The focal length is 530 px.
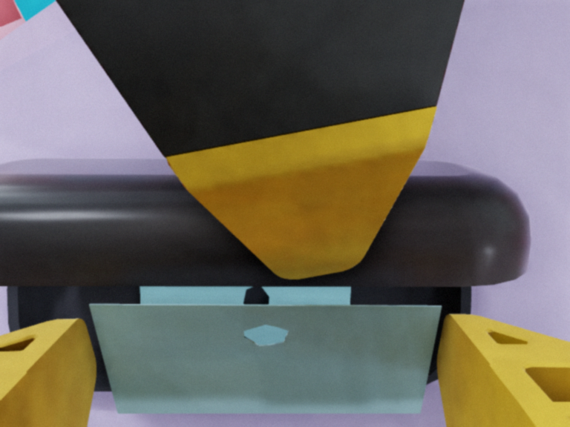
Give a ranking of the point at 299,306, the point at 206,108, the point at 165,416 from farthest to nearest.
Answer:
1. the point at 165,416
2. the point at 299,306
3. the point at 206,108

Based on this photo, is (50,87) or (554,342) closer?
(554,342)

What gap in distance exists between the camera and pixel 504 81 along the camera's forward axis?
0.17 metres

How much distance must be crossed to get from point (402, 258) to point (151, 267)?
1.87 inches

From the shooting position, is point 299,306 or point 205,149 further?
point 299,306

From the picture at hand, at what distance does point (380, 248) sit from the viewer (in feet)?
0.33

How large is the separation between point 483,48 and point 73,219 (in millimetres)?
140

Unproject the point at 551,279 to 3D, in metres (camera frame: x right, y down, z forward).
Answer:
(0.083, 0.021, 0.167)

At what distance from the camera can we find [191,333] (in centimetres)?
9.5

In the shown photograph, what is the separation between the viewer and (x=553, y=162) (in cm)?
17.2

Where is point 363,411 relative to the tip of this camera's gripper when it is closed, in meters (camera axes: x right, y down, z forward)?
(0.019, 0.018, 0.010)

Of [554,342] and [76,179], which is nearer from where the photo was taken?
[554,342]

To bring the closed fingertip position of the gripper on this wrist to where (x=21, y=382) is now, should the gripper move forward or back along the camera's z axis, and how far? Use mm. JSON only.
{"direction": "back", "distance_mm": 26}

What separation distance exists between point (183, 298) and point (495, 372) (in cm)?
10.8

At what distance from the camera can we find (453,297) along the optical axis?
158 millimetres

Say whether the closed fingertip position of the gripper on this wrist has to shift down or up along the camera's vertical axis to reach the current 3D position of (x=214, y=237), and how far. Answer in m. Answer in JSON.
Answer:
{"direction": "up", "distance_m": 0.017}

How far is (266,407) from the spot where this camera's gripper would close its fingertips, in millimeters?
19

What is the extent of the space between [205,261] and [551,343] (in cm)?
6.0

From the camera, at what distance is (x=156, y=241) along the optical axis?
10.0 cm

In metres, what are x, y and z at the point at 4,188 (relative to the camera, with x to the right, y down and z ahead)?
(-0.055, -0.005, 0.104)

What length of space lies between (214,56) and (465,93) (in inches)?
5.06

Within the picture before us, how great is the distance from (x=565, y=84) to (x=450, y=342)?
12.4 centimetres

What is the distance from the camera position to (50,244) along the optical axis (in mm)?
100

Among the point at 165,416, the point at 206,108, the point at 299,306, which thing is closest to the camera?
the point at 206,108

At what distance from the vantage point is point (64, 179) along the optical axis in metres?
0.11

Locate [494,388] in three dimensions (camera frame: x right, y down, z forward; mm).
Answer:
(28, 23, 71)

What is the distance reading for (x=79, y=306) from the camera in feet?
0.54
